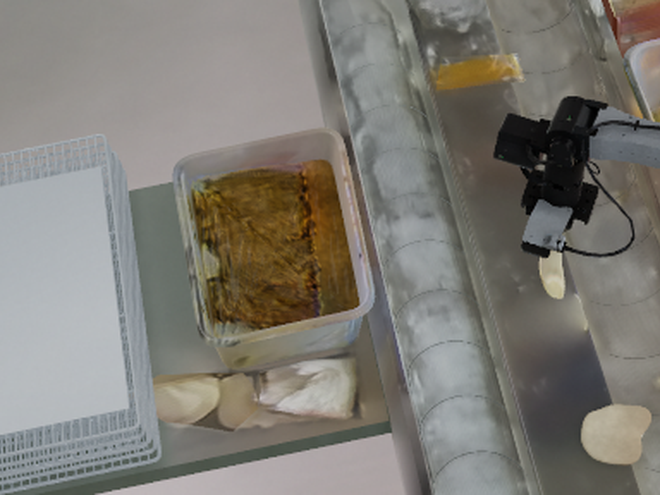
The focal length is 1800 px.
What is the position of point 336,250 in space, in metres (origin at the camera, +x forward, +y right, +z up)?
(2.853, 0.010, -0.004)

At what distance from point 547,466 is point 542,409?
97 millimetres

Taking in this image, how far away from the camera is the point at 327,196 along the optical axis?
9.569ft

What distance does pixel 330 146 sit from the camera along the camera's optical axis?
9.670 ft

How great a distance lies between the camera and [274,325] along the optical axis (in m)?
2.771

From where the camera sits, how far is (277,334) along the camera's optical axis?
270.4 centimetres

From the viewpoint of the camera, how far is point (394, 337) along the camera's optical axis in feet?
9.038

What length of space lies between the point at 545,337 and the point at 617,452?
0.231 meters

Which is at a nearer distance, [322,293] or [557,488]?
[557,488]

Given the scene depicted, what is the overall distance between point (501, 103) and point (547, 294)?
1.330 ft

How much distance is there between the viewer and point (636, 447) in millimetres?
2589

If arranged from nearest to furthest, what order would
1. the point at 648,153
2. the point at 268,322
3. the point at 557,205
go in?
1. the point at 648,153
2. the point at 557,205
3. the point at 268,322

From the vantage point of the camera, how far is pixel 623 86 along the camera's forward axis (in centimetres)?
301.7

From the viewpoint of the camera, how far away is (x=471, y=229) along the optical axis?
287.4 cm

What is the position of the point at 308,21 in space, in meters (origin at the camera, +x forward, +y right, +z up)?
(3.237, -0.039, 0.407)

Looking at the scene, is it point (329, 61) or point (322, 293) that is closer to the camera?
point (322, 293)

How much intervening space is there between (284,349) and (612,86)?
73.6 centimetres
